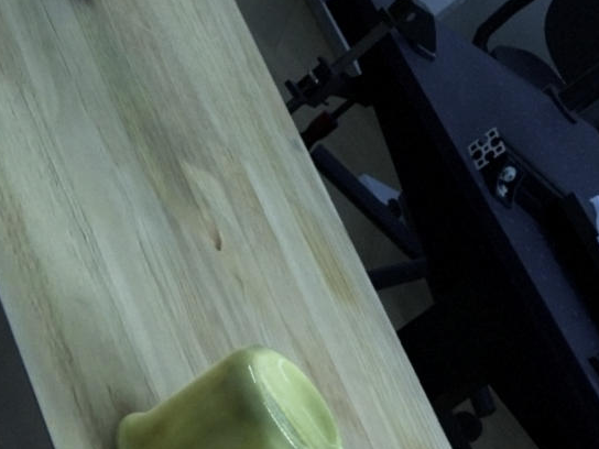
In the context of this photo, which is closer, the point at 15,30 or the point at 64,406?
the point at 64,406

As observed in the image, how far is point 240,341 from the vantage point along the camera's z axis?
1.222m

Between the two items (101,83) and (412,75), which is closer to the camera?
(101,83)

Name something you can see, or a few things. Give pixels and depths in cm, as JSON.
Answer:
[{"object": "yellow mug", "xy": [252, 398], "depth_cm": 96.9}]

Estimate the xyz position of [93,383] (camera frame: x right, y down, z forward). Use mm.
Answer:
(-111, 85, 1028)

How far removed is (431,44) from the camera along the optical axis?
1728 mm

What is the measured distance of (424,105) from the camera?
165.2cm

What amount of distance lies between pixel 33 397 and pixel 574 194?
80.6 centimetres

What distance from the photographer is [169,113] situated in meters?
1.364

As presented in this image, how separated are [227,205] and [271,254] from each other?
0.048 metres

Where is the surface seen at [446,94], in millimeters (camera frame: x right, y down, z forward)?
(131, -116, 1718)

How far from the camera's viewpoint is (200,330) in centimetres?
118.3

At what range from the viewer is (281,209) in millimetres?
1433

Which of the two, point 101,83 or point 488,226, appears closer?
point 101,83

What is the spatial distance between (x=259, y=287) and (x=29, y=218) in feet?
0.839

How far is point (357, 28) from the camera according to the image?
1.701 metres

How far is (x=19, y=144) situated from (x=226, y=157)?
0.960ft

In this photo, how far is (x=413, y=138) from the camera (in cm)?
164.8
